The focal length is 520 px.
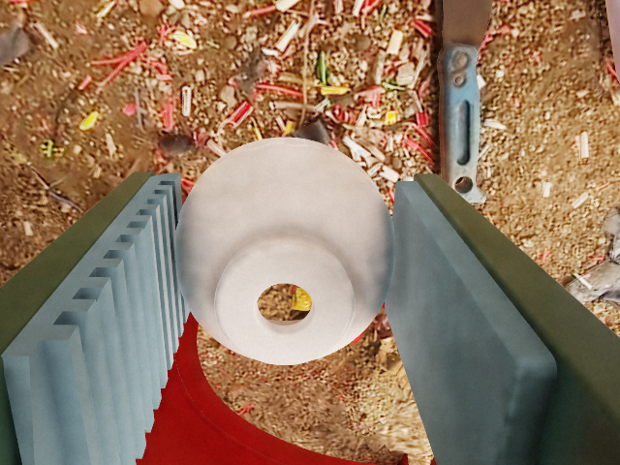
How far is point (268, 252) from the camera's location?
2.49 inches

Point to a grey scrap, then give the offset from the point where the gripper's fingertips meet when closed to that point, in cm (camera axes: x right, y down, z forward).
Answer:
[607,281], offset (23.2, 3.5, 32.8)

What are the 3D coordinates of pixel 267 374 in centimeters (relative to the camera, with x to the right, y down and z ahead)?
(-3.5, 11.8, 43.6)

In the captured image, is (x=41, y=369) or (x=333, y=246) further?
(x=333, y=246)

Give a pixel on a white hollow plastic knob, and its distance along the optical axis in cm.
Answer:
(299, 230), 6.7 cm

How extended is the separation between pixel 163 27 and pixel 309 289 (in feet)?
1.034

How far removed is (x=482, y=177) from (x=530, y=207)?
0.145ft

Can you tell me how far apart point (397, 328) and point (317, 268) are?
0.068ft

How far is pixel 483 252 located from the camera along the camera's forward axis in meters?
0.054

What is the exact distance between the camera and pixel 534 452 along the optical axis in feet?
0.136

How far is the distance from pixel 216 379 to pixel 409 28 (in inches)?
12.06

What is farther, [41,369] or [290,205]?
[290,205]

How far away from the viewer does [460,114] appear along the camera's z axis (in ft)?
1.129

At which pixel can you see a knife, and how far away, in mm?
[458, 68], 332 mm

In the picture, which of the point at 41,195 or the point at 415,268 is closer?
the point at 415,268

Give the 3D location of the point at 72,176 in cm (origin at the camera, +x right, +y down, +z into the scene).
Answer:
(-16.9, -4.0, 36.6)

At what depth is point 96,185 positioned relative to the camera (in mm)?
369

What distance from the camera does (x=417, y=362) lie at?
0.218 ft

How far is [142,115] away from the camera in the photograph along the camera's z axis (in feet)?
1.157

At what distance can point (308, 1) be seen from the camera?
0.331 m
